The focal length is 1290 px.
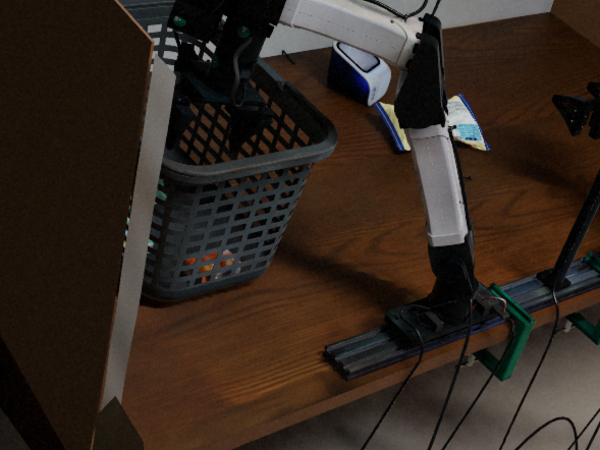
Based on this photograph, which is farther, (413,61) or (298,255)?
(298,255)

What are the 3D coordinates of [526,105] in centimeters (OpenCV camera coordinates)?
(46.0, -24.4, 260.8)

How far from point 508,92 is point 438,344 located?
0.88 meters

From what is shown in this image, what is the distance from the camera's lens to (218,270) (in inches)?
72.68

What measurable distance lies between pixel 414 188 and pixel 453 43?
0.61 m

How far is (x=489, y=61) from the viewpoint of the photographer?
2.73m

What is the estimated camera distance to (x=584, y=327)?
86.25 inches

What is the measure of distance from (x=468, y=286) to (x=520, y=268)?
0.32 metres

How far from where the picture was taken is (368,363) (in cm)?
182.5

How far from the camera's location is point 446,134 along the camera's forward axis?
5.695ft

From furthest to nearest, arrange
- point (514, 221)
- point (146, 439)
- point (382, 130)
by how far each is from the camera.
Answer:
point (382, 130) → point (514, 221) → point (146, 439)

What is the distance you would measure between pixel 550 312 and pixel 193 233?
0.64 m

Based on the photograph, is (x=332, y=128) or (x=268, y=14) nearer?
(x=268, y=14)

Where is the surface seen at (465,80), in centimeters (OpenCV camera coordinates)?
(33.8, -29.5, 263.2)

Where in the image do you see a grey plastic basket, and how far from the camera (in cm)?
[187,232], 174.8 cm

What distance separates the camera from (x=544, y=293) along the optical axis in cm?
205.9

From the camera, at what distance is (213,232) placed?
1981mm

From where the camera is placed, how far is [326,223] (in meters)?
2.12
